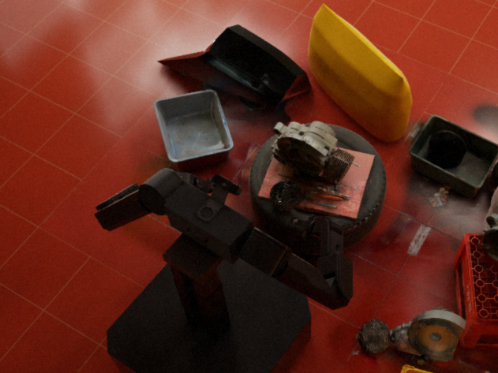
The grey tray at (205,128) measures 0.31 meters across.
From the grey tray at (205,128) to the yellow sack at (377,96) it is 0.86 meters.
End to end, the yellow sack at (377,96) spans about 0.67 meters.
From where the picture was taken, the dark green bin at (477,171) is about 3.27 meters away.
